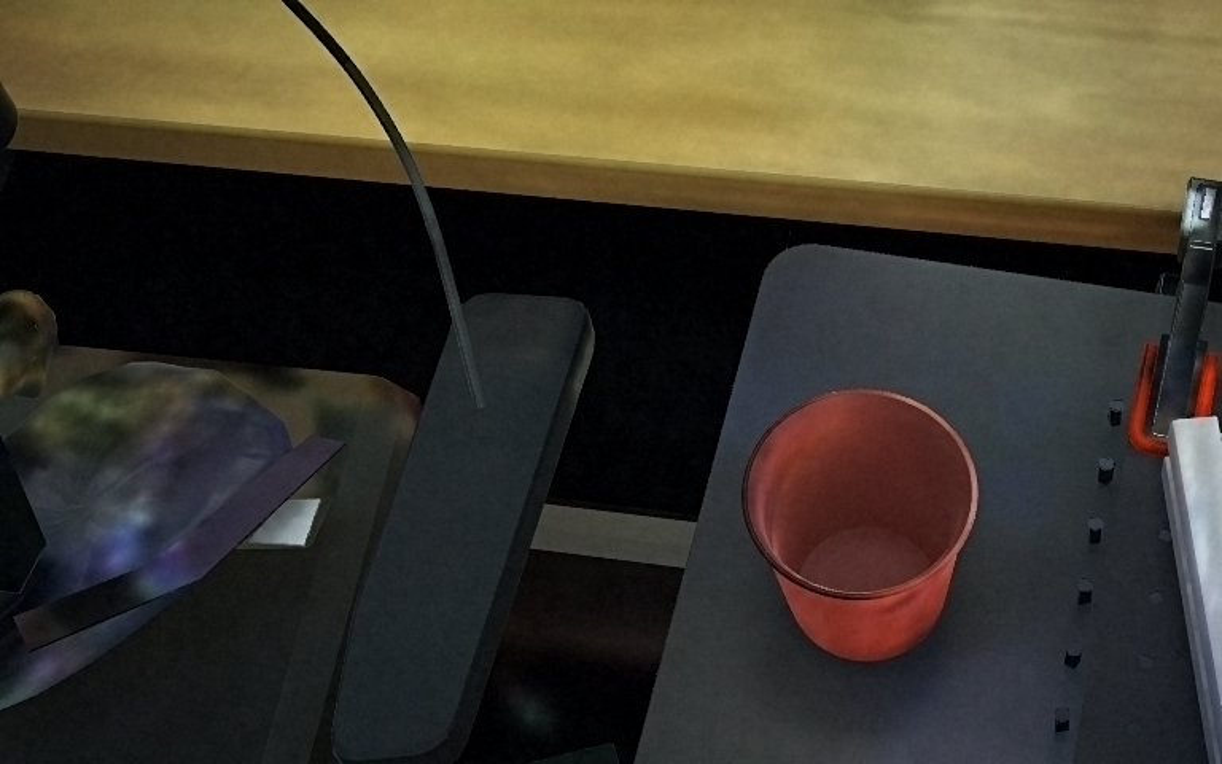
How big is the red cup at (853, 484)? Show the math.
True span ≈ 9.5 cm
Edges: (808, 401), (932, 626)
Span in pixels = √((932 − 808)² + (626 − 401)²) = 257 px
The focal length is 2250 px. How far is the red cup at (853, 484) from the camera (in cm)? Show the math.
Distance = focal length × true span ÷ span in pixels = 2250 × 9.5 ÷ 257 = 83.2 cm
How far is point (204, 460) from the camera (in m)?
1.127
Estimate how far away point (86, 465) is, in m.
1.132
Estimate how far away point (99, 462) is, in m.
1.134
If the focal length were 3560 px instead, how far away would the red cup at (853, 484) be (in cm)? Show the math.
Distance = focal length × true span ÷ span in pixels = 3560 × 9.5 ÷ 257 = 131.6 cm
